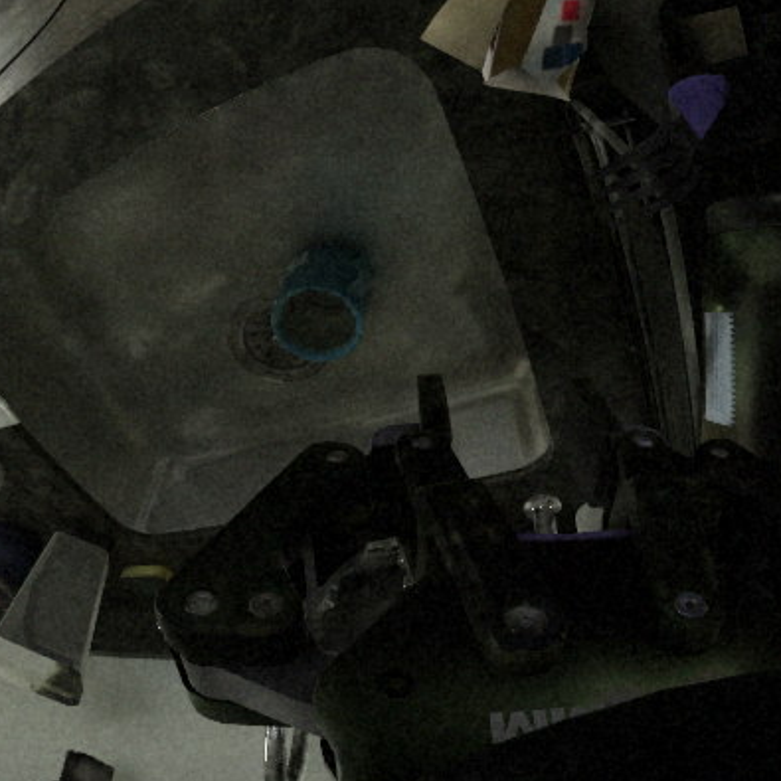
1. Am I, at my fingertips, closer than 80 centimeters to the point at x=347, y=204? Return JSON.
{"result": true}
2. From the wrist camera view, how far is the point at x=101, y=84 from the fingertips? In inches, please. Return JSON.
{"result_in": 13}
